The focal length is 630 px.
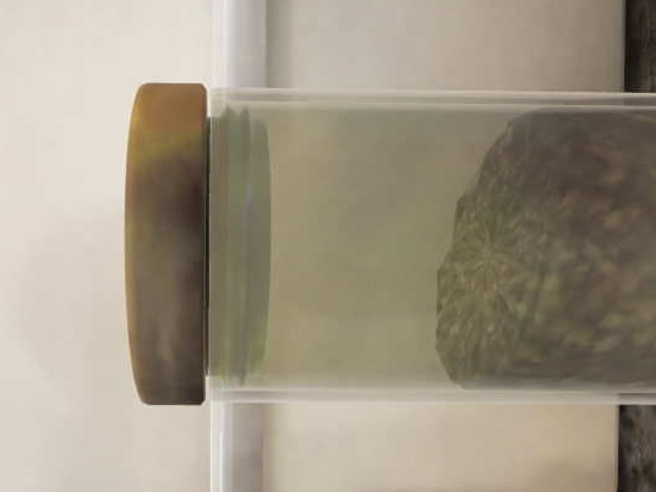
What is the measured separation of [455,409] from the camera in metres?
0.17

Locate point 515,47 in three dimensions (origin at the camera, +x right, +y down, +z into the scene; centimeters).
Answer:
(4.9, -5.3, 19.2)

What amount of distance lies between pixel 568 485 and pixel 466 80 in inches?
4.54

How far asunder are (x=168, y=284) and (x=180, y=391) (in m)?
0.02

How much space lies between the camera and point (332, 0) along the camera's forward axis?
178 millimetres

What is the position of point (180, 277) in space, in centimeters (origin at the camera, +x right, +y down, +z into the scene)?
(-1.9, 0.4, 8.1)

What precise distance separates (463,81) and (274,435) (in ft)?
0.35

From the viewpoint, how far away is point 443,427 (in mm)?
174

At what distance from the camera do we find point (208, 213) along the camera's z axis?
8.7cm

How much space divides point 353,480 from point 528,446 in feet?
0.17

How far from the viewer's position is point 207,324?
0.294 ft

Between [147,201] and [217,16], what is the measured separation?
0.11 meters

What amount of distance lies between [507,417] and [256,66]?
0.377ft

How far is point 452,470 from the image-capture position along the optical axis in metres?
0.17

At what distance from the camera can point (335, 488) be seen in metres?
0.16

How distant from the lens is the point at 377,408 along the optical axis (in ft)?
0.56

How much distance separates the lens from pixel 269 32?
0.566 feet

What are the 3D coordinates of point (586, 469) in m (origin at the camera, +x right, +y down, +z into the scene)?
(0.072, 0.063, 0.184)
